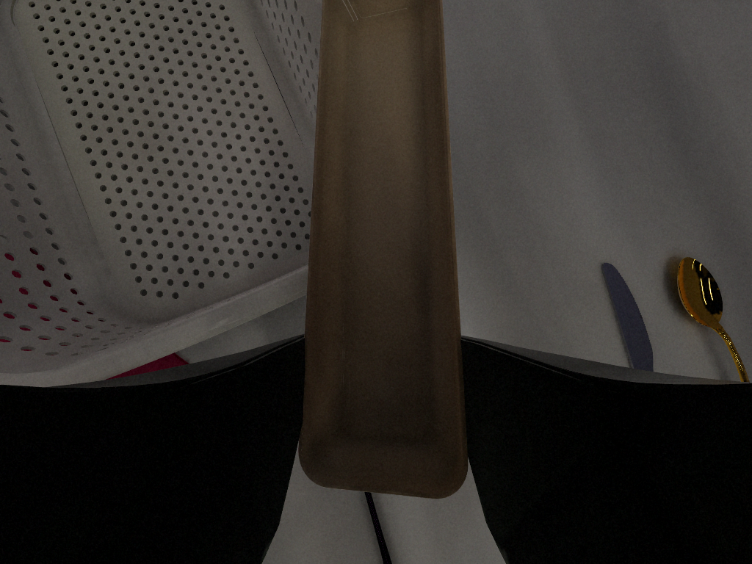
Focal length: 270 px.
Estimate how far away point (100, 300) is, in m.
0.19
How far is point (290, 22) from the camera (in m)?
0.18
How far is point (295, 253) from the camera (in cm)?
21.1
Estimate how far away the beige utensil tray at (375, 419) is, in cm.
9.4
